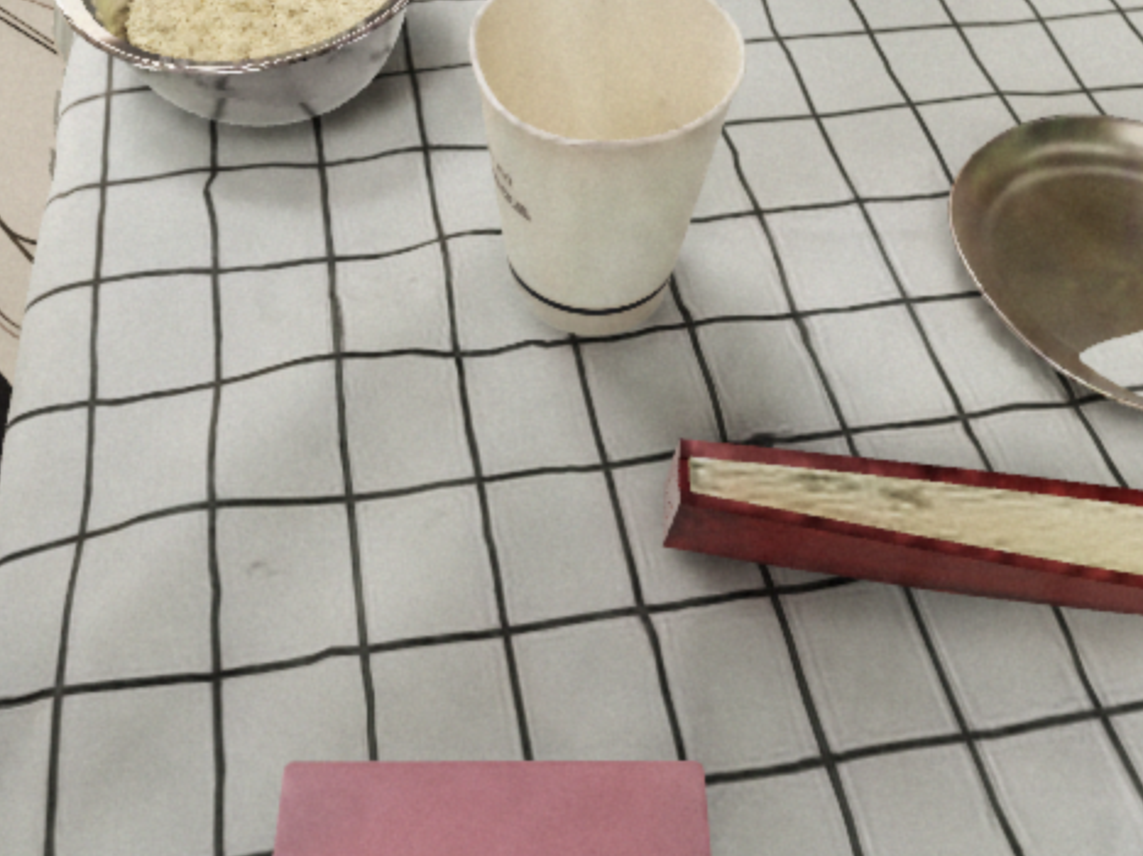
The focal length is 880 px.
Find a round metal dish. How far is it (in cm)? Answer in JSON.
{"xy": [1038, 223], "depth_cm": 31.4}
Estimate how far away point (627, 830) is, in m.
0.10
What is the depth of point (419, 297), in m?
0.29
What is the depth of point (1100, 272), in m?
0.30
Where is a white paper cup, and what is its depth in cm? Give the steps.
Position in the image: (578, 189)
Edge pixels: (482, 101), (704, 182)
Span in the image = sqrt((704 - 482)^2 + (182 - 101)^2) = 236 px
True span: about 6.4 cm
Depth = focal length * true span / span in the image = 880 * 6.4 / 236 = 23.9 cm
